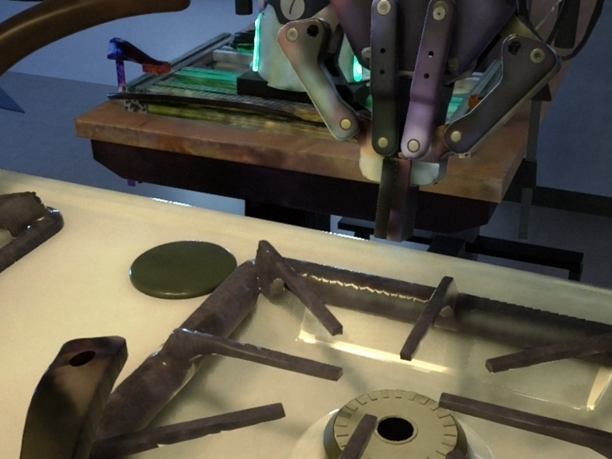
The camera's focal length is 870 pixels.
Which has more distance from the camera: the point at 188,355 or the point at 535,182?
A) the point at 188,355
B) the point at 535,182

B

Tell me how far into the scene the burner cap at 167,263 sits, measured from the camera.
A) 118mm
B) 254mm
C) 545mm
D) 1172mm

C

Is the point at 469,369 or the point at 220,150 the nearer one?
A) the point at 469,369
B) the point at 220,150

A

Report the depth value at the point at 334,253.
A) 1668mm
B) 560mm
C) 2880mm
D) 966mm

B

